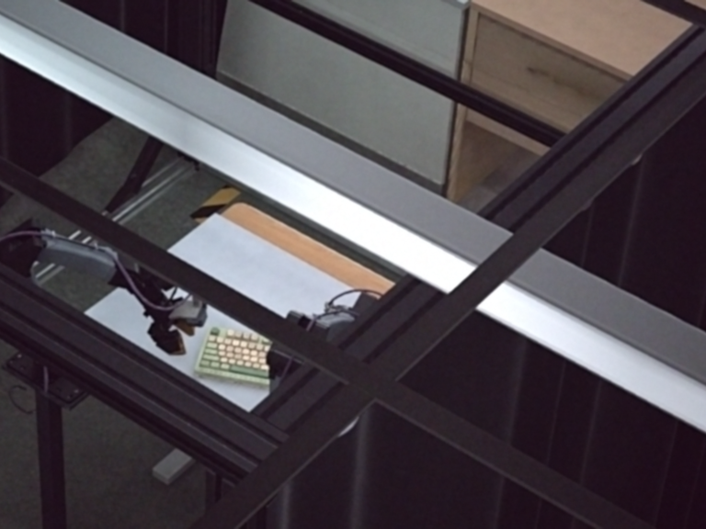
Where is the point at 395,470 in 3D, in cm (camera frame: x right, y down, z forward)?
(5.6, 27.0, 253.5)

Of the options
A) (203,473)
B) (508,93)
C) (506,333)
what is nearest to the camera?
(506,333)

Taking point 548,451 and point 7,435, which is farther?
point 7,435

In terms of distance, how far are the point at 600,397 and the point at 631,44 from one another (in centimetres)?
242.2

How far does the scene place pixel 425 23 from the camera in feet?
18.48

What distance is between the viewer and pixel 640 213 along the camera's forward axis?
291.1cm

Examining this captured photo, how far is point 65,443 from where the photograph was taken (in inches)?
202.30

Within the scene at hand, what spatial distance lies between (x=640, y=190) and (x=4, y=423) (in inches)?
107.88

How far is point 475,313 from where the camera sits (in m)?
2.49

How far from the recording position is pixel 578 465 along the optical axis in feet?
10.23

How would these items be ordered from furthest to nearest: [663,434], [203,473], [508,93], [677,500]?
[508,93]
[203,473]
[677,500]
[663,434]

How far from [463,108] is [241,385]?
1.61 metres

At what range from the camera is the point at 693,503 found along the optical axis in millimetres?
3999

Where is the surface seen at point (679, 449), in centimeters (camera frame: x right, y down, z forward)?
(62.4, 35.4, 369.3)

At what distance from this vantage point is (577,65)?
212.87 inches

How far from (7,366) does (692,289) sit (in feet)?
5.99

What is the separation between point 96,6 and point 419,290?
10.304 ft

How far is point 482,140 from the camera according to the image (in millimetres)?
5948

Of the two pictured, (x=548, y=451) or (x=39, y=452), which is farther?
(x=39, y=452)

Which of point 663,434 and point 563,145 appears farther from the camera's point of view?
point 663,434

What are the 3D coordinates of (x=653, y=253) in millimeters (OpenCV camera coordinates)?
(471, -17, 3033)

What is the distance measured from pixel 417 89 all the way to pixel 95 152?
3.455ft

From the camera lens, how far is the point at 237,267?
15.583ft
